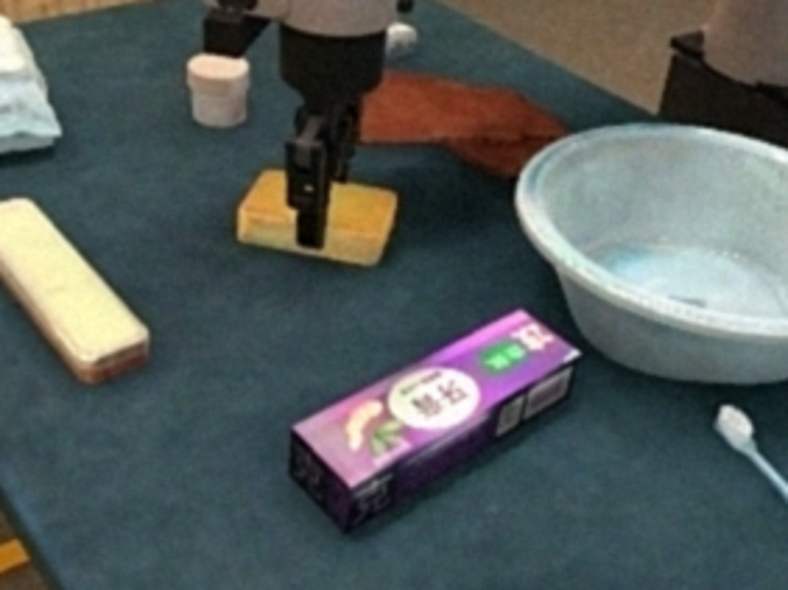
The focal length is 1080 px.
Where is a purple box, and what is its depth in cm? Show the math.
Location: (490, 373)
Endpoints: (407, 369), (463, 462)
Span in the image = sqrt((463 - 407)^2 + (462 - 369)^2) = 109 px
True span: about 6.4 cm
Depth = focal length * true span / span in the image = 1080 * 6.4 / 109 = 63.4 cm
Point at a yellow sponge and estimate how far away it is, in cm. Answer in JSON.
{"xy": [359, 230], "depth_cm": 79.1}
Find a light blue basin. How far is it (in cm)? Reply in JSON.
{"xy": [781, 258], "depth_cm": 82.0}
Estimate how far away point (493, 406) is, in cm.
63.0
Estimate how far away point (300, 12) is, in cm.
69.4
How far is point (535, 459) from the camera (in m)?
0.648
